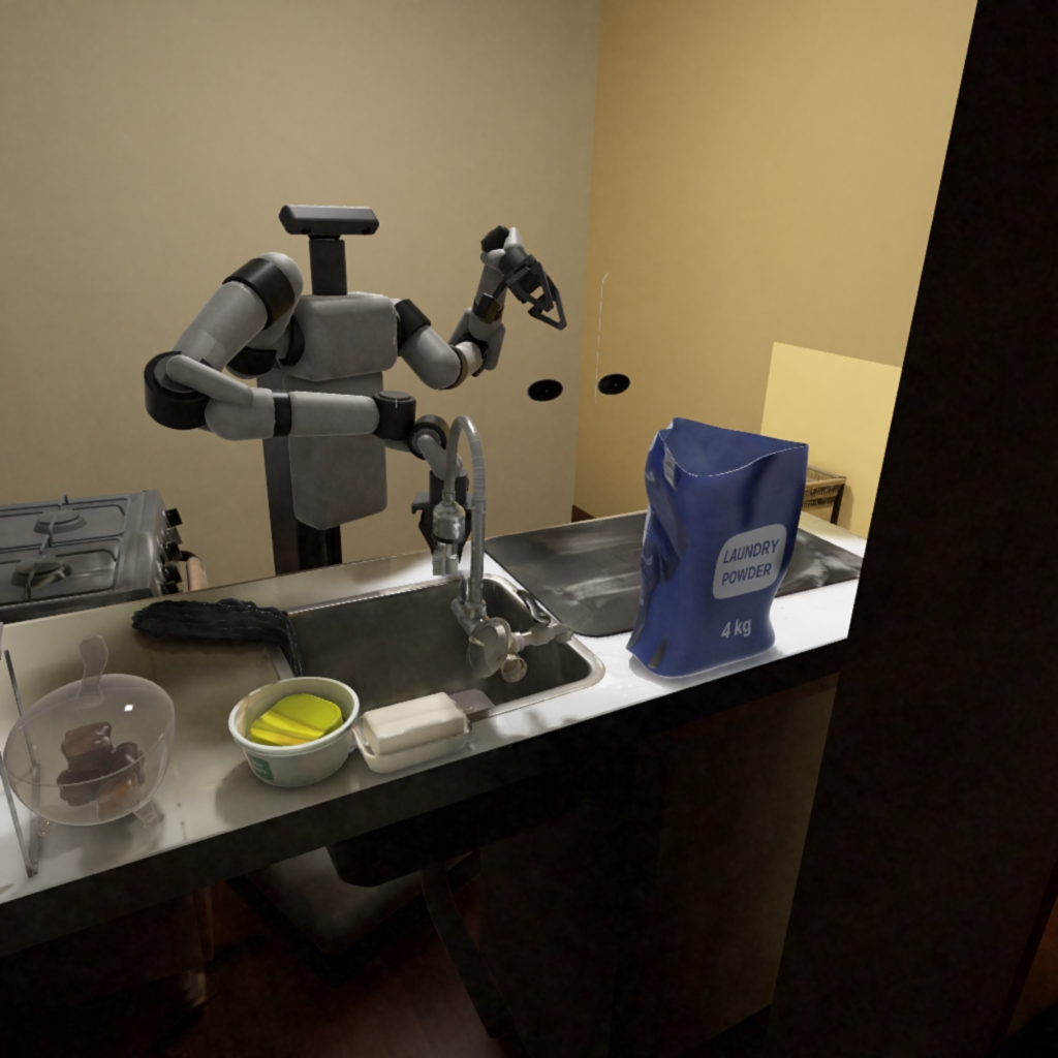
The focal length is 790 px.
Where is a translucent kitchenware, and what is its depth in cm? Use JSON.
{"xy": [71, 738], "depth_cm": 67.5}
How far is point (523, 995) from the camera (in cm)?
148.2
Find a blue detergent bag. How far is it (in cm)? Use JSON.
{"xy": [729, 512], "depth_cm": 93.5}
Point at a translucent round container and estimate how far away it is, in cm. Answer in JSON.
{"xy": [98, 799], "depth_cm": 67.7}
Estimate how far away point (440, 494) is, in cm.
116.9
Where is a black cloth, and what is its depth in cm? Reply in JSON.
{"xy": [223, 627], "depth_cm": 106.8}
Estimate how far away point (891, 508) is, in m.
0.78
